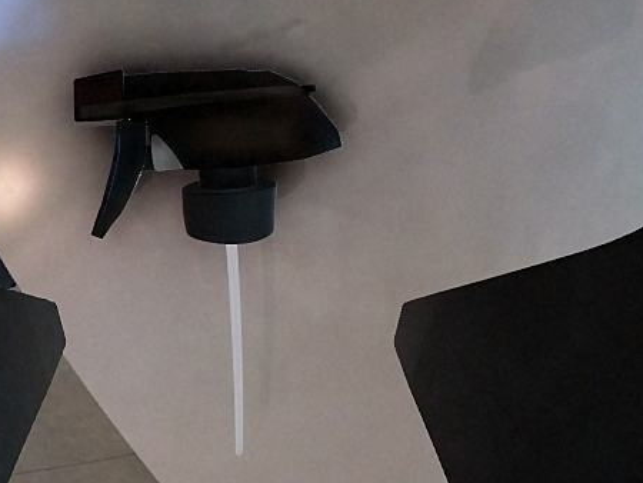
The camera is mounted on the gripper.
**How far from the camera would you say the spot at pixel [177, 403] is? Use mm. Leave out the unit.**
231

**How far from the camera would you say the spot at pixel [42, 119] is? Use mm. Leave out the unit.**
149

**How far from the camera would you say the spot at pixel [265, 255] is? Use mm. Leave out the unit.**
195

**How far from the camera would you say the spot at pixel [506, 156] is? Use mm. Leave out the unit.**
193

